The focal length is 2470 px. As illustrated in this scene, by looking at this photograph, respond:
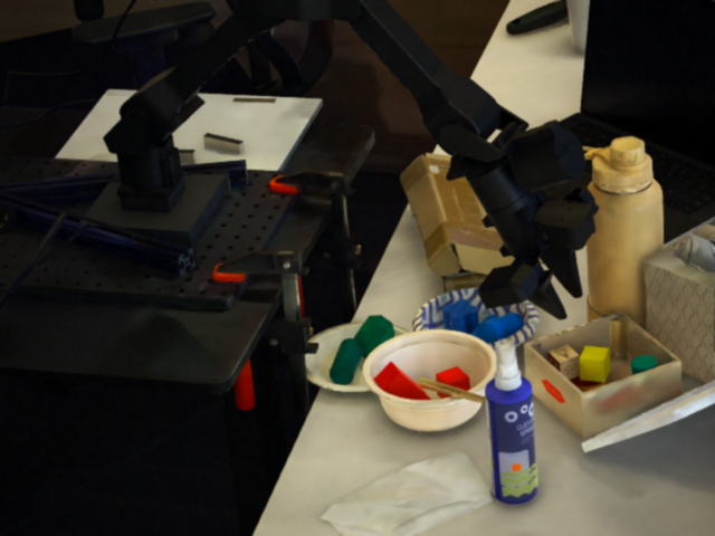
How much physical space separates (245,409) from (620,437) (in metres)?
0.49

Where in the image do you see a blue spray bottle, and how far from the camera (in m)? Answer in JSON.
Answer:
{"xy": [511, 411], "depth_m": 2.611}

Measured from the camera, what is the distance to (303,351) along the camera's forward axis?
2860mm

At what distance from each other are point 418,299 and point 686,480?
51.1cm

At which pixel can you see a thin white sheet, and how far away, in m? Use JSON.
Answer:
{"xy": [363, 511], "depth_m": 2.680}

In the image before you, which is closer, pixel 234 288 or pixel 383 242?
pixel 234 288

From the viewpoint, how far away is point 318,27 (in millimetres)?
4441

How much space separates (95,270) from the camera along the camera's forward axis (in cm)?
287.9

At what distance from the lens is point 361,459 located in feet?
9.10

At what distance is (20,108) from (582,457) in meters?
0.99

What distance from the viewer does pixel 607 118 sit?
11.181 ft

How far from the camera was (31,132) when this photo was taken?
3.24 metres

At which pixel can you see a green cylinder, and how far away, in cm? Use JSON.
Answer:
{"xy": [349, 357], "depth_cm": 290.5}

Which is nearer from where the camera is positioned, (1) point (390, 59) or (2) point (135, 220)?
(1) point (390, 59)

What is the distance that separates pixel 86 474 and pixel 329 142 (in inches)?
46.98

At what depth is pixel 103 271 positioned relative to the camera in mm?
2876

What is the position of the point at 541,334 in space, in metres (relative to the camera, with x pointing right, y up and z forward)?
(0.221, -0.080, 2.972)

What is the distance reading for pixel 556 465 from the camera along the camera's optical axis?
273.3 cm

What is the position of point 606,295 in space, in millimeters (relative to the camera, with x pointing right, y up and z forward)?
(291, -32, 2889)

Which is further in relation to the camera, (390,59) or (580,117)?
(580,117)
